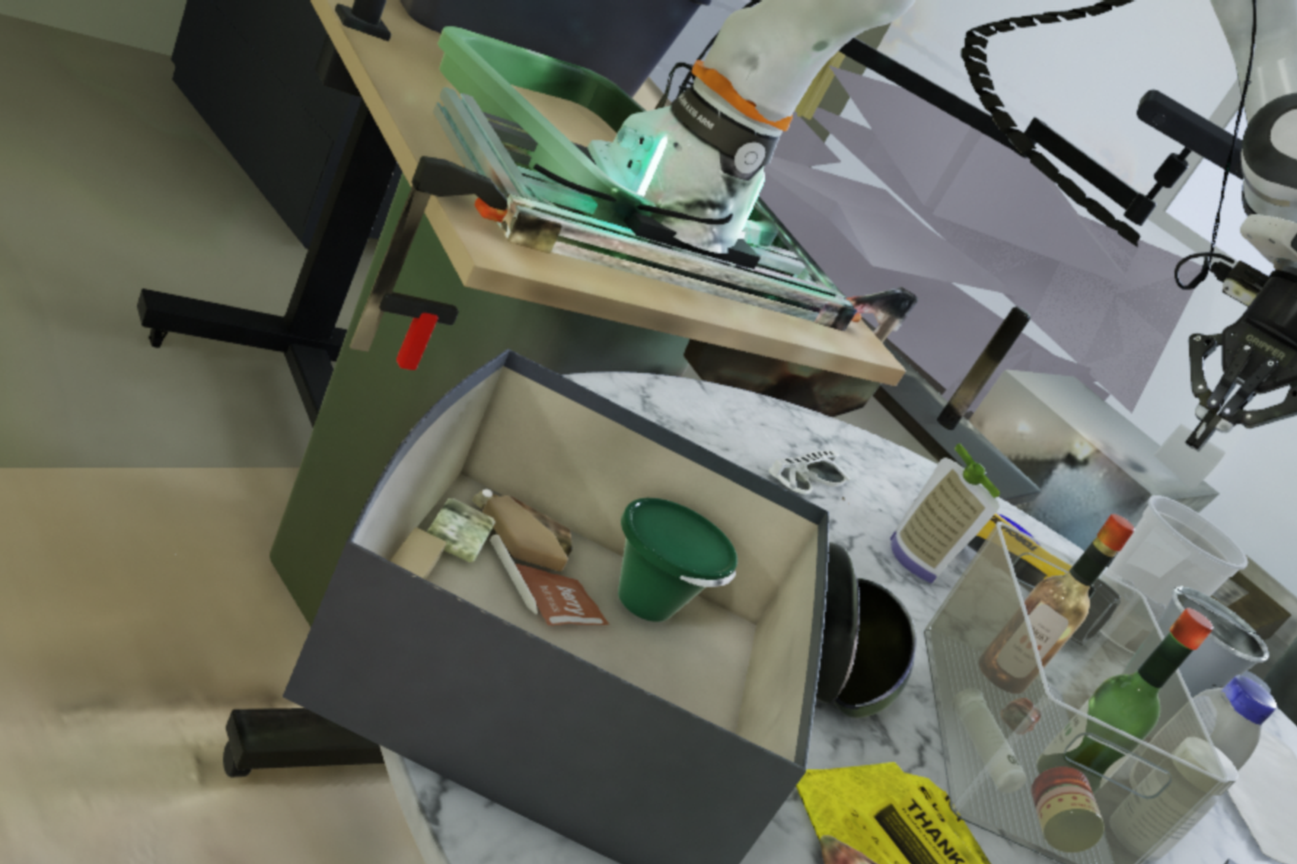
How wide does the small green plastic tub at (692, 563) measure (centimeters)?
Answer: I'd estimate 8.4 cm.
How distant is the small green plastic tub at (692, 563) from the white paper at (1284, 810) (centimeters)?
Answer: The distance is about 66.8 cm.
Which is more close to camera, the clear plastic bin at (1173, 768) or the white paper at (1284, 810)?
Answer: Looks like the clear plastic bin.
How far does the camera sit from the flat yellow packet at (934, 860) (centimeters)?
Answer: Roughly 82.9 cm from the viewpoint.
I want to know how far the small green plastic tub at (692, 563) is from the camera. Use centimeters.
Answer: It's 86.2 cm away.
